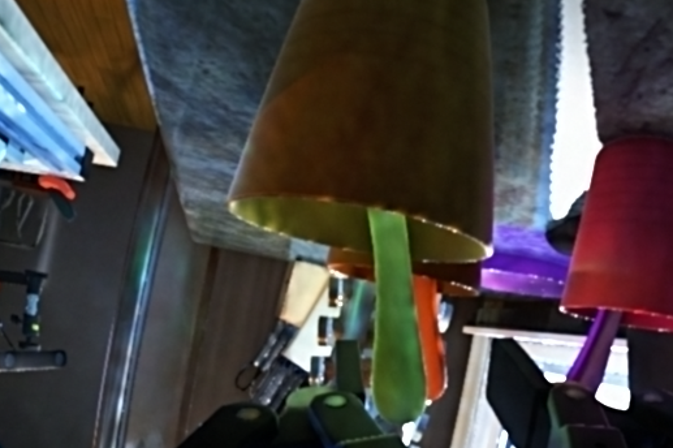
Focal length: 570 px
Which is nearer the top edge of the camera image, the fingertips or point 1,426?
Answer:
the fingertips
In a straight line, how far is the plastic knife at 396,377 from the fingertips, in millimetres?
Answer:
44
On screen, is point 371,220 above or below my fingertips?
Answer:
above
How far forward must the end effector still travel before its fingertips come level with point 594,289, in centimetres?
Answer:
6.2
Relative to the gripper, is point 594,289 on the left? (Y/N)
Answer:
N
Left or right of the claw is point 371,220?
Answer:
left
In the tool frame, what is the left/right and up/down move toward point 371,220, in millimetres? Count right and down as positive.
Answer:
[-14, -39]
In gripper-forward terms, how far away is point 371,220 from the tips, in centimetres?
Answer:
3.1
